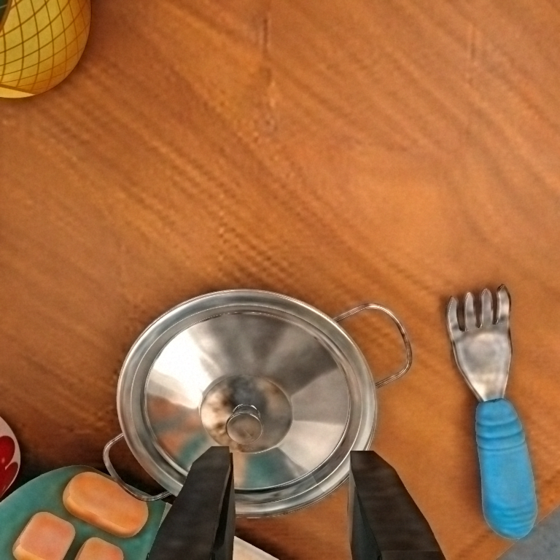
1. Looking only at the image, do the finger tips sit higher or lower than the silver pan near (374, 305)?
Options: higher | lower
lower
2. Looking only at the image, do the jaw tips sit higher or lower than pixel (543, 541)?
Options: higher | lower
higher
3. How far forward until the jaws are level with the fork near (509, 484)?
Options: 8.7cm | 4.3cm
4.3cm
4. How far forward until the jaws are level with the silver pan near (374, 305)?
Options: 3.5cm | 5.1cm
3.5cm
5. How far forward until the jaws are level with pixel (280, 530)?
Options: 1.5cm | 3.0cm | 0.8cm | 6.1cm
6.1cm
